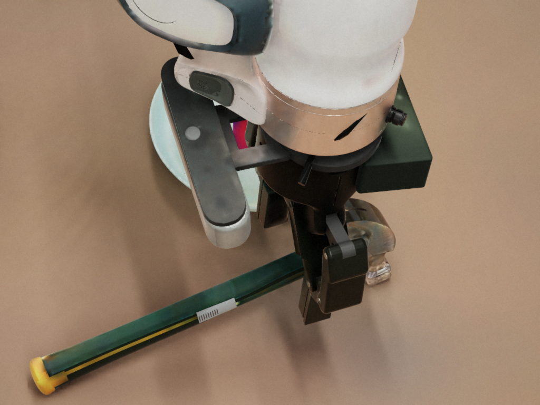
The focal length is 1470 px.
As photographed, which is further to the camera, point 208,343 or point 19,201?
point 19,201

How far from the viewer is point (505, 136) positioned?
3.958ft

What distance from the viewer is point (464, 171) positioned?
1.182 metres

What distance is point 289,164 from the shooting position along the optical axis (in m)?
0.898

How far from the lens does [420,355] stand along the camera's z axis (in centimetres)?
107.3

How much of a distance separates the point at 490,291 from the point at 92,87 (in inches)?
14.59

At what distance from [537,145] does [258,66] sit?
1.378 feet

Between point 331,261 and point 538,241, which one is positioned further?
point 538,241

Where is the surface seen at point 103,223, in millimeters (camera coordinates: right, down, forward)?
(-128, 16, 1134)

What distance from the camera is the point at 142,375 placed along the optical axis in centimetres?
105.2

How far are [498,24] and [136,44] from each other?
0.316m

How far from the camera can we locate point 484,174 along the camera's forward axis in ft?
3.874

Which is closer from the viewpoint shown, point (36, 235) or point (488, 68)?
point (36, 235)

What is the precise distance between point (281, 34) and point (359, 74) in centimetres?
5.2

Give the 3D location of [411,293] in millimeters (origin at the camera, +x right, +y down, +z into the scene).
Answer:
(106, 69, 1106)

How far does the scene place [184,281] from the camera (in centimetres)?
110.4

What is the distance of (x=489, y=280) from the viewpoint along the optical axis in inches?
43.97
